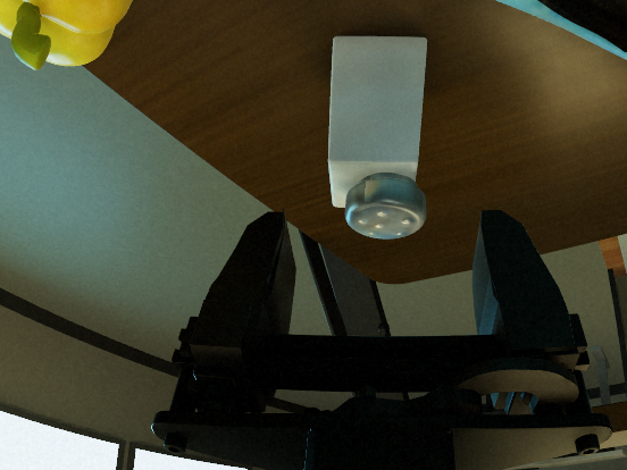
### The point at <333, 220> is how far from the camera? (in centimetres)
Close to 30.7 cm.

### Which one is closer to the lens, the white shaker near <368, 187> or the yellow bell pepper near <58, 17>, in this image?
The yellow bell pepper is closer.

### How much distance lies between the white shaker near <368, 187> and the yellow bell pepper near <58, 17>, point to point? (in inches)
Close to 4.0 in.

